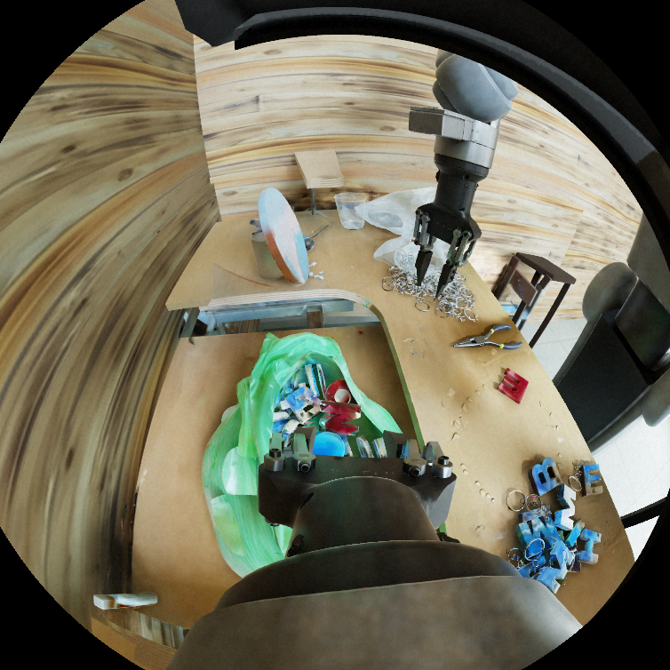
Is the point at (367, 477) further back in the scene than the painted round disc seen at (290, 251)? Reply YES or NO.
NO
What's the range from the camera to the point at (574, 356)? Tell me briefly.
The distance from the camera to the point at (574, 356) is 383 mm.
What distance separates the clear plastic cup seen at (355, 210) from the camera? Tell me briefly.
The range from the camera to the clear plastic cup seen at (355, 210) is 575 mm.
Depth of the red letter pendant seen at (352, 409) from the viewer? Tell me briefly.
The range from the camera to the red letter pendant seen at (352, 409) is 297 mm.
